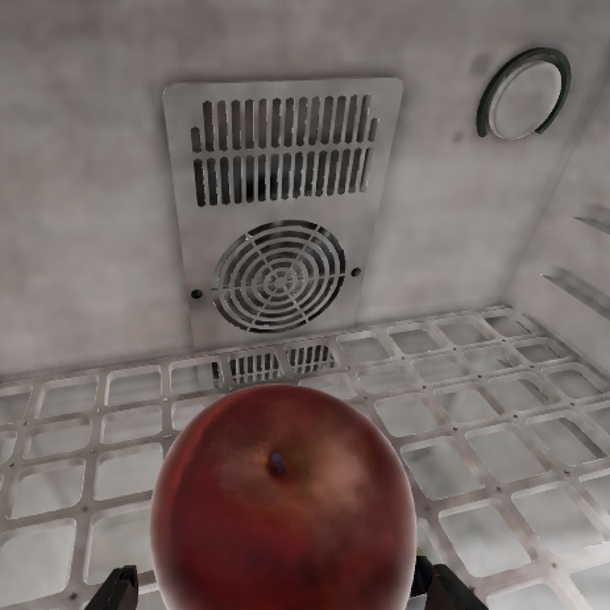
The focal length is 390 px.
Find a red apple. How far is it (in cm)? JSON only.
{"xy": [257, 567], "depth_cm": 8.9}
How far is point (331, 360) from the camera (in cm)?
27.9
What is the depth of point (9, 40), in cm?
14.0
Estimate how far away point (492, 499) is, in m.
0.169
